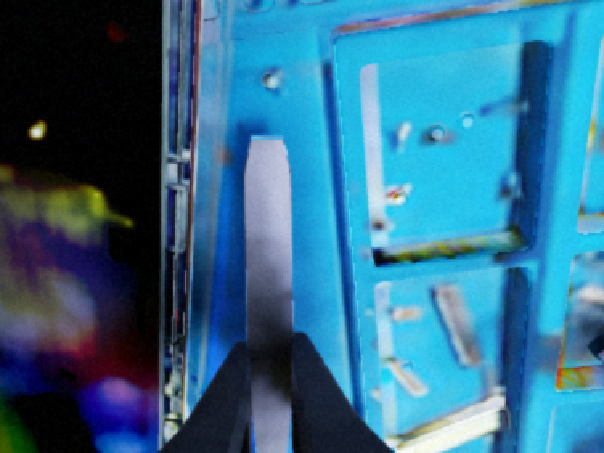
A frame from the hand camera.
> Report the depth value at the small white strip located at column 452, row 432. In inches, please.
The camera is 5.4in from the small white strip located at column 452, row 432.
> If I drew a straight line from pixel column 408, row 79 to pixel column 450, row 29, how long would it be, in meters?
Estimated: 0.013m.
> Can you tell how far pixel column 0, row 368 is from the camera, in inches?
I'd estimate 4.3in.
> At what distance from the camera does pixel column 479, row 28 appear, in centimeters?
Around 8.2cm.
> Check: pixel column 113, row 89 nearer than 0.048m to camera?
No.
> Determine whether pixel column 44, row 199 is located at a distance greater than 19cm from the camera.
No.
